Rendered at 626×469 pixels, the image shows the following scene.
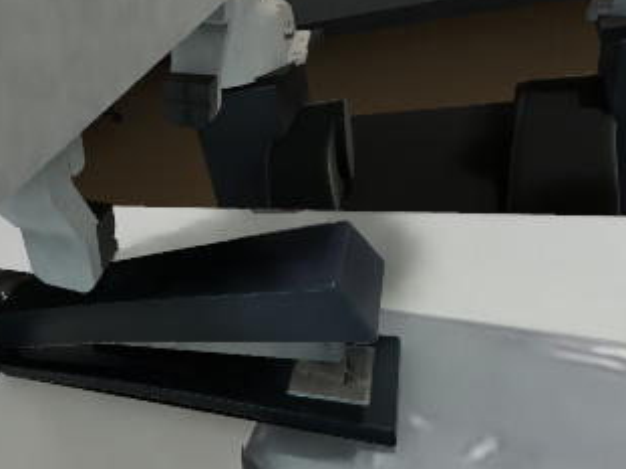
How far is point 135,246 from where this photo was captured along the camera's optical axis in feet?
0.941

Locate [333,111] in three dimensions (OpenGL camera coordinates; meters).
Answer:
(0.017, 0.185, -0.815)

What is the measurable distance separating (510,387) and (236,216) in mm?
160

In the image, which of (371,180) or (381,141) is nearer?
(371,180)

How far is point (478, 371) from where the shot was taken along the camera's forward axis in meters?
0.197

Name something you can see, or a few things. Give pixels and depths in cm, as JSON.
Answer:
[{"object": "black stapler", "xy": [290, 337], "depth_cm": 15.7}]

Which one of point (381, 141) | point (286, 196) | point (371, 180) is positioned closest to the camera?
point (286, 196)

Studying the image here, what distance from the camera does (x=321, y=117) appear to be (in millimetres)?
805

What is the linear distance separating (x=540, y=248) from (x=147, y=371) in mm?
165

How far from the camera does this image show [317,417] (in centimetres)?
17.4

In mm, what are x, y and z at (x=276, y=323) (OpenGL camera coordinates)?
(-12, -26, -155)

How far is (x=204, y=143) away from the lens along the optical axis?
32.15 inches

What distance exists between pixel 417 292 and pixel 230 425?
0.308 ft

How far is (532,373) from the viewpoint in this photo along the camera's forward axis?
19.5 cm

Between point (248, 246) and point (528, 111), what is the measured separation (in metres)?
0.618

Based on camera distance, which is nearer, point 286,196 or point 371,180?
point 286,196

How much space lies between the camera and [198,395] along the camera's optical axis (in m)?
0.183

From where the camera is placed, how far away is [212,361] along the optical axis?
0.638 ft
